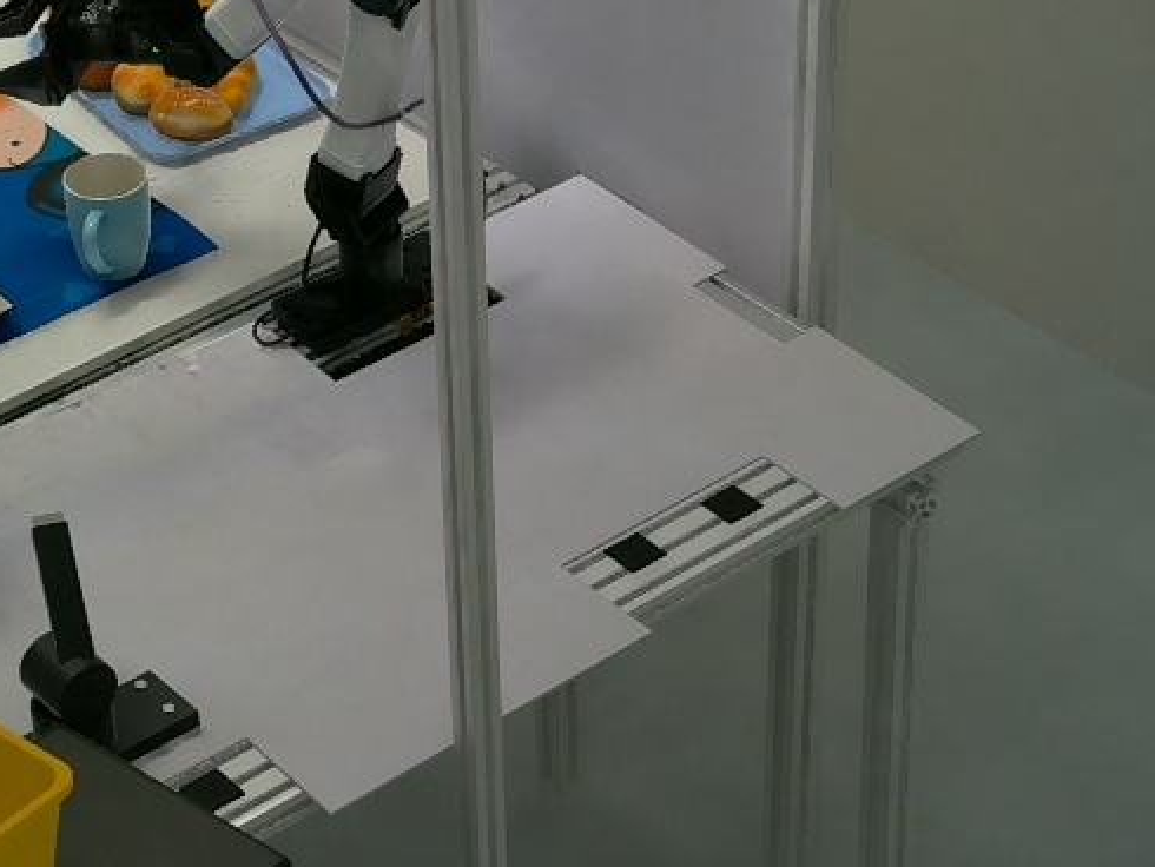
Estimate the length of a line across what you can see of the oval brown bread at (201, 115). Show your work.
Actual span: about 8.5 cm
Edge pixels: (149, 115), (230, 115)
Apparent span = 230 - 149 = 81 px
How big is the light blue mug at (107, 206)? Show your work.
Actual span: about 12.4 cm
Edge pixels: (107, 153), (107, 280)
Apparent span = 280 - 153 = 127 px
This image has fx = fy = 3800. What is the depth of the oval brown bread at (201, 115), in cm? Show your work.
Depth = focal length * actual span / apparent span = 3800 * 8.5 / 81 = 398.8 cm
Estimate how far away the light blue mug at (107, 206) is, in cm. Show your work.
Depth = focal length * actual span / apparent span = 3800 * 12.4 / 127 = 371.0 cm
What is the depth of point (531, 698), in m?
3.169
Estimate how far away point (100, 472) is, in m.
3.452
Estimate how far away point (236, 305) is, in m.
3.697
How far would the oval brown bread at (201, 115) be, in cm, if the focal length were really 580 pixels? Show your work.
Depth = focal length * actual span / apparent span = 580 * 8.5 / 81 = 60.9 cm
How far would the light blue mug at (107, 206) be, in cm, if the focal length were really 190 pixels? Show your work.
Depth = focal length * actual span / apparent span = 190 * 12.4 / 127 = 18.6 cm
